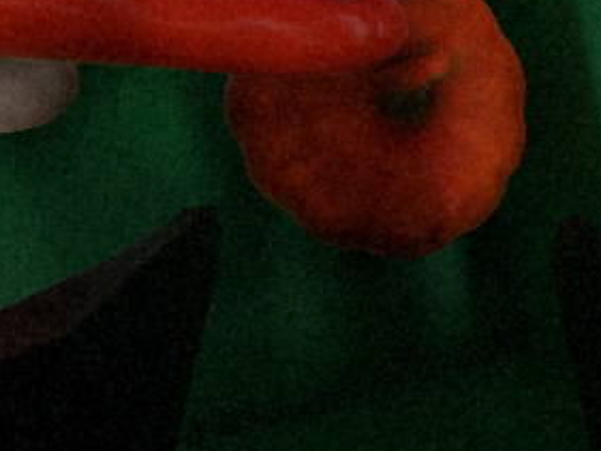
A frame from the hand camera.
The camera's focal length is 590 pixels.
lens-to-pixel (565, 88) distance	0.139 m
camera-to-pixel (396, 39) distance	0.111 m
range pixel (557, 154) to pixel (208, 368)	0.118 m
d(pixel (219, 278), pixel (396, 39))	0.100 m
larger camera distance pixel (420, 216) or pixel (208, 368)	pixel (208, 368)
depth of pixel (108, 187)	0.180 m
